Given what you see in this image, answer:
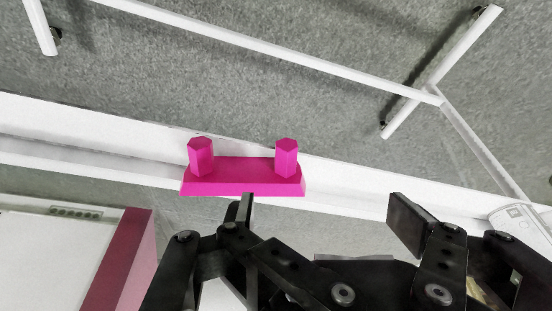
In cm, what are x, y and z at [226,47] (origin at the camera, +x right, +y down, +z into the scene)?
(-17.9, -38.8, 86.9)

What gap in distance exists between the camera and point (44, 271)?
1.313 meters

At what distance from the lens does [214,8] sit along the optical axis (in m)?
0.778

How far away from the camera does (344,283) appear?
7.1cm

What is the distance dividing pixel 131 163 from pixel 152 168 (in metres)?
0.025

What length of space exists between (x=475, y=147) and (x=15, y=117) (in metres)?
0.931

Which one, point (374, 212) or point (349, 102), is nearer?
point (374, 212)

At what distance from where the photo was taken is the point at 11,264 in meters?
1.290

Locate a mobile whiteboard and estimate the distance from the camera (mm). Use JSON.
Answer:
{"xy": [322, 183], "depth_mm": 360}

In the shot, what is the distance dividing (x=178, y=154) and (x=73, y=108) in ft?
0.373

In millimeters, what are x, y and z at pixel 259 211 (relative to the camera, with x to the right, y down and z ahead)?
(-122, 401, 1745)

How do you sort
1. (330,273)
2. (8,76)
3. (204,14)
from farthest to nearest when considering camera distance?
1. (8,76)
2. (204,14)
3. (330,273)

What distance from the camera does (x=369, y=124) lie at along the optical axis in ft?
3.757

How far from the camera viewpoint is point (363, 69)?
93.8cm

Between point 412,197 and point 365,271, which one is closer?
point 365,271

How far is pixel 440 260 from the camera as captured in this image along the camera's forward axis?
83 mm

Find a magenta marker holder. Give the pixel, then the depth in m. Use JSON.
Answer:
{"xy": [200, 175], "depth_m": 0.270}

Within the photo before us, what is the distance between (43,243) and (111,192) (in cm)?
41.9

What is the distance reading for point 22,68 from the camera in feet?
3.022
